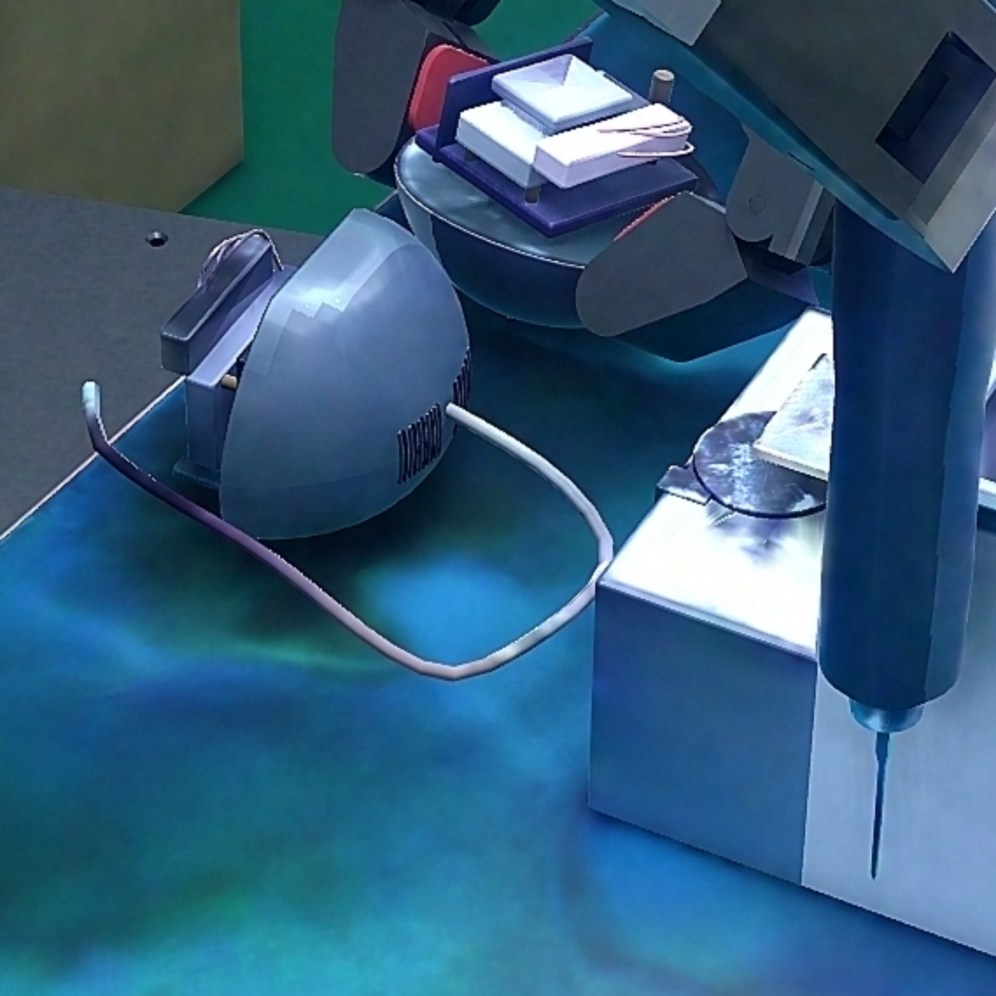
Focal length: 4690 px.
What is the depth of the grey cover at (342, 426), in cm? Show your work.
Real size ≈ 14.3 cm
Endpoints: (197, 288), (558, 631)
Size in the image = √((558 - 197)² + (631 - 288)²) = 498 px
Depth = focal length × real size / size in the image = 4690 × 14.3 / 498 = 134.7 cm
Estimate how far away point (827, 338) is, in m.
1.257
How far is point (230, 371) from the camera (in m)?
1.298
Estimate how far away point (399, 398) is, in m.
1.284
